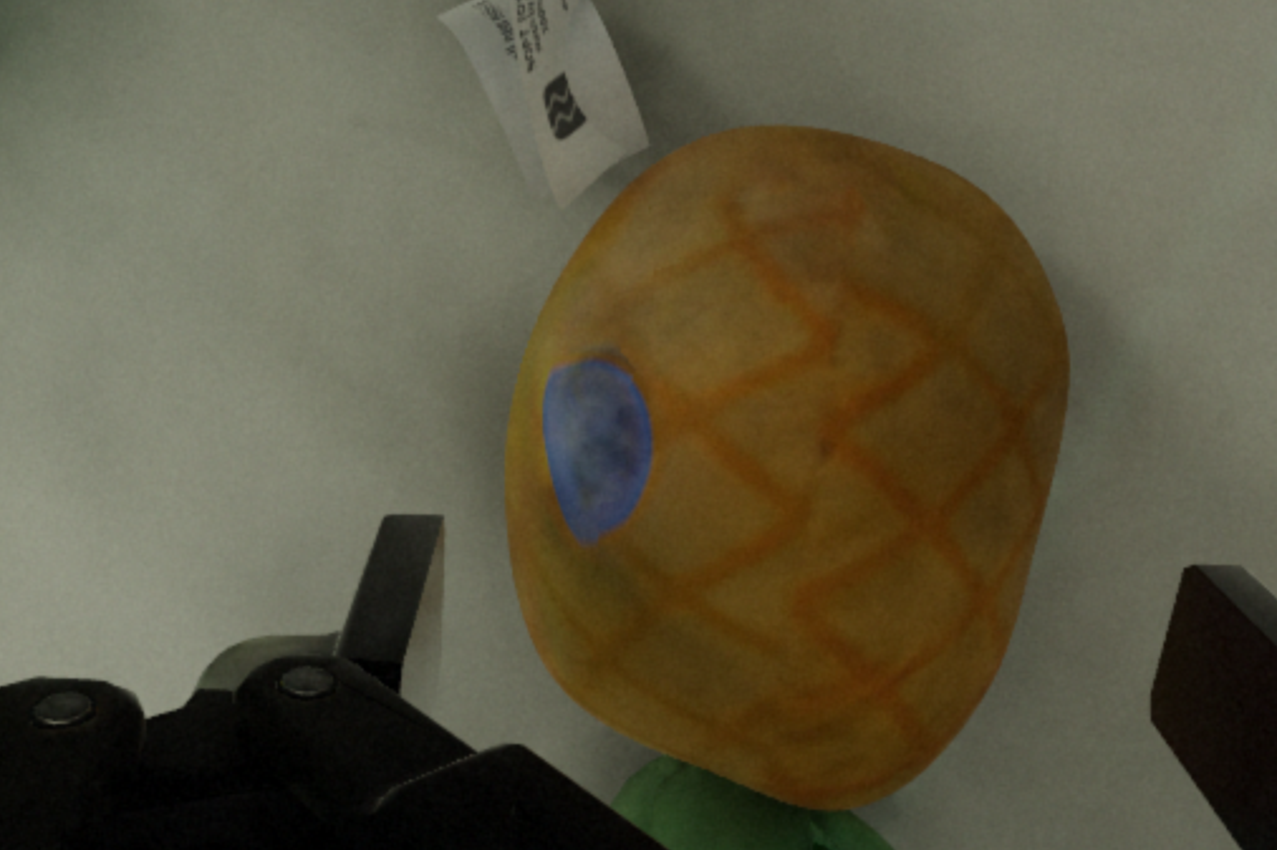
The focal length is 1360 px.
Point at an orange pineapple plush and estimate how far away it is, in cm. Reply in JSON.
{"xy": [869, 366], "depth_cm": 16.4}
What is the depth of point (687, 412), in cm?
17.0
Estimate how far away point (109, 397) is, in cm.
24.5
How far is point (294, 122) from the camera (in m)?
0.243
